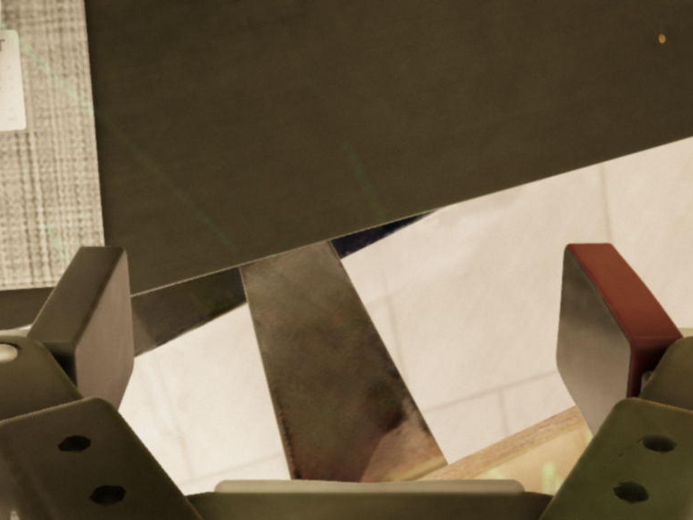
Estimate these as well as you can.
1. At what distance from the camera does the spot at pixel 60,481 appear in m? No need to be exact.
It's 0.09 m away.
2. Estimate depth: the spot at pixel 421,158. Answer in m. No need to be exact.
Roughly 0.52 m.
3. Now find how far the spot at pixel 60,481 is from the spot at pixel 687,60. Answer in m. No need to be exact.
My estimate is 0.49 m.
